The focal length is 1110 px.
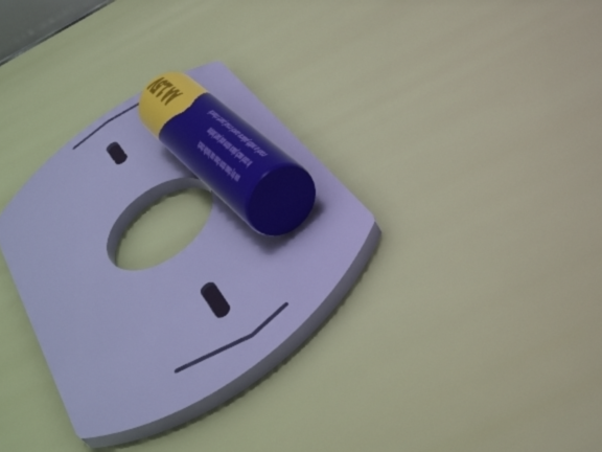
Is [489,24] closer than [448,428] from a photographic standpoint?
No

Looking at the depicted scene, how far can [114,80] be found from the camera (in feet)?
0.881

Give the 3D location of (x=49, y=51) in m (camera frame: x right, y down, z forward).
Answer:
(-0.067, -0.046, 0.295)

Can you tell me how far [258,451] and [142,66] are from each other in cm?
12.6

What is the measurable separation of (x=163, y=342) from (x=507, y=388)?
62 mm

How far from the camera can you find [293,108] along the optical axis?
0.227 meters

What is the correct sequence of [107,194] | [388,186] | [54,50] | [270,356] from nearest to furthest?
[270,356] → [388,186] → [107,194] → [54,50]

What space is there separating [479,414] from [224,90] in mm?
105

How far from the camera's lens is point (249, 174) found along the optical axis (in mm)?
186

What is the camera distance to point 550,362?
0.157 m

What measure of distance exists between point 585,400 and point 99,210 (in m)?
0.113

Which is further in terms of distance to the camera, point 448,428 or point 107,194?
point 107,194

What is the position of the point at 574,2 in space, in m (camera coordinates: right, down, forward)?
(0.051, -0.042, 0.209)

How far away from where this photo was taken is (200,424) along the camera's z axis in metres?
0.179

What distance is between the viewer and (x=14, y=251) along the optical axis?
0.230m

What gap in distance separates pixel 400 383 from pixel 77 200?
9.5 centimetres

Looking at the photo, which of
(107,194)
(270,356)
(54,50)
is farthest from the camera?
(54,50)

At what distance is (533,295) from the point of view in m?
0.166

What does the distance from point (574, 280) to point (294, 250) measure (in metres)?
0.049

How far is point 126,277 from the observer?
207mm

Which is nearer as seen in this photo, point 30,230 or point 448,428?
point 448,428

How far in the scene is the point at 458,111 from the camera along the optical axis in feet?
0.665

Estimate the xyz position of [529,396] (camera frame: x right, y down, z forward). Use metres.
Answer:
(0.031, 0.023, 0.155)
